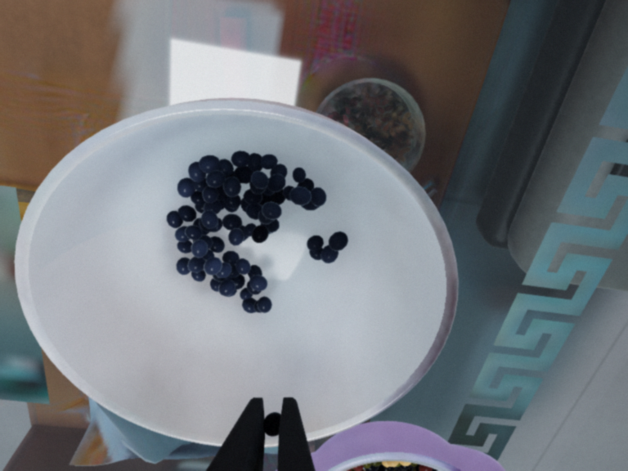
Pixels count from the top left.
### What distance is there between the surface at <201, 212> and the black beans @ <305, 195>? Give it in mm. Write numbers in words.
thirty-nine millimetres

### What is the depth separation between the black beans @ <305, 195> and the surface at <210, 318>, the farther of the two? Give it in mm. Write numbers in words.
twenty-nine millimetres

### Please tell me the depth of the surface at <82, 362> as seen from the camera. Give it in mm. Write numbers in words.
one hundred forty-eight millimetres

